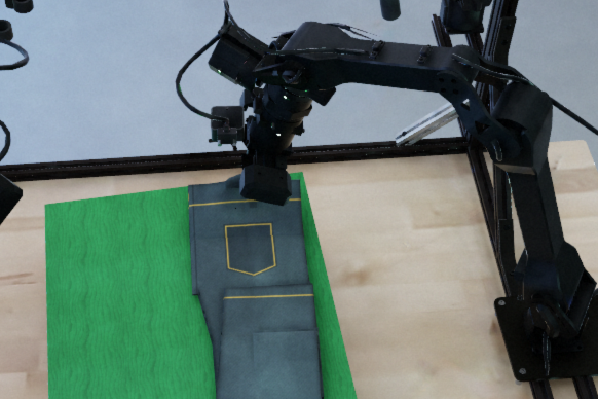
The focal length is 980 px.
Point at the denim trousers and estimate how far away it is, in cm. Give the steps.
Pixel: (266, 250)
Opposite edges: (198, 297), (312, 284)
Span in pixels = √((312 - 198)² + (297 - 284)²) = 115 px
Real span ≈ 14.6 cm
Distance from the camera = focal length × real span / span in pixels = 980 × 14.6 / 115 = 124.4 cm
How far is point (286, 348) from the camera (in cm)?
117.7
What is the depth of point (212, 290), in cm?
124.5
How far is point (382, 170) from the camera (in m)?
1.51
